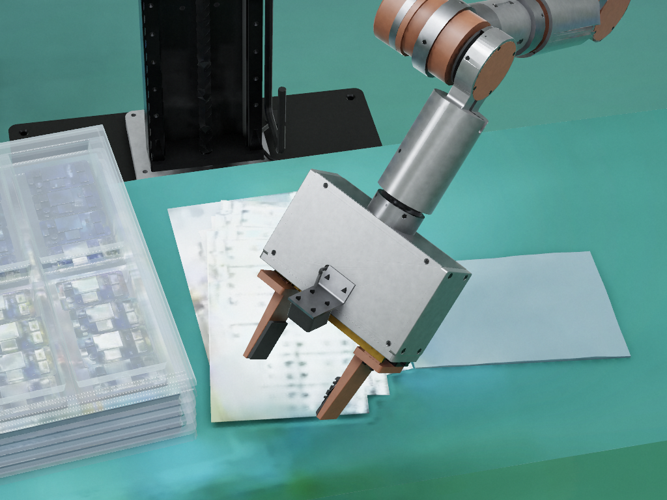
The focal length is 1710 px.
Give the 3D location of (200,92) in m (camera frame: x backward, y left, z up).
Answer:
(-2.028, 0.158, 0.187)

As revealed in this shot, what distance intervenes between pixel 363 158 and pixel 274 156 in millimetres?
456

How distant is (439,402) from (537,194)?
299 mm

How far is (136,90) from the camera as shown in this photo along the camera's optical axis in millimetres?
2876

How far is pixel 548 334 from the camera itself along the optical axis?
155.8cm

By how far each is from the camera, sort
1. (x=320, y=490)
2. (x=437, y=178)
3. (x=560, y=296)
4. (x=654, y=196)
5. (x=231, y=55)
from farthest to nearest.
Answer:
(x=231, y=55) > (x=654, y=196) > (x=560, y=296) > (x=320, y=490) > (x=437, y=178)

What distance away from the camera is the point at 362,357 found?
1295mm

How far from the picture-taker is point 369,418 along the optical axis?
148.5 cm

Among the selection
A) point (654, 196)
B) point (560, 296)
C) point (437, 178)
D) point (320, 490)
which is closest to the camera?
point (437, 178)

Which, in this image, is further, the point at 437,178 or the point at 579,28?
the point at 579,28

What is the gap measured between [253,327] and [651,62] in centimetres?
161.6

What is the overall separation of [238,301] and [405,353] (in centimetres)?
31.6

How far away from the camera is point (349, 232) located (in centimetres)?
130.3

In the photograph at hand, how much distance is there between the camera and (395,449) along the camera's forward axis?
1461 millimetres

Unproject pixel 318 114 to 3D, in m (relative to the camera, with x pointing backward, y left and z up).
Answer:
(-2.240, 0.019, 0.178)

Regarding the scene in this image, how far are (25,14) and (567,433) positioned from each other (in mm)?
1805

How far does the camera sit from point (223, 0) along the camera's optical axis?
6.489 feet

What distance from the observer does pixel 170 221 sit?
5.434ft

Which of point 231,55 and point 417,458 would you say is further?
point 231,55

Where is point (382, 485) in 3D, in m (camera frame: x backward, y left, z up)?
(-1.432, -0.041, -0.197)

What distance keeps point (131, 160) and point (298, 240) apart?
873mm

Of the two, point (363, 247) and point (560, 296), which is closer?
point (363, 247)

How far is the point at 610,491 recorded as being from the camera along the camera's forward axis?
1.44m
